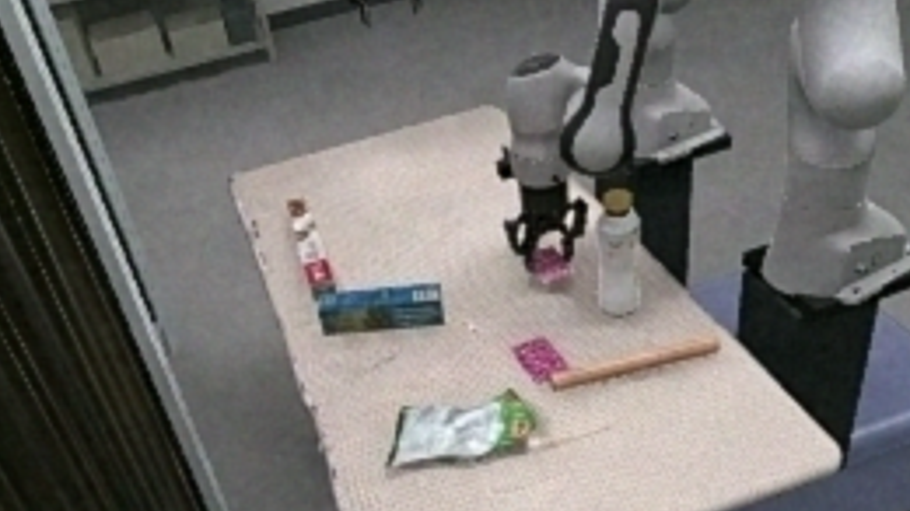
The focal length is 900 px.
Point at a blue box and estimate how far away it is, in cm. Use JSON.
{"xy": [334, 320], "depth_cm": 140.9}
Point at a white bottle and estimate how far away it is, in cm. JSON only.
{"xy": [617, 253], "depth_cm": 128.8}
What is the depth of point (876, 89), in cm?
105.1
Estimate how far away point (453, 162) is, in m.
1.831
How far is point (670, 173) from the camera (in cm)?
172.5
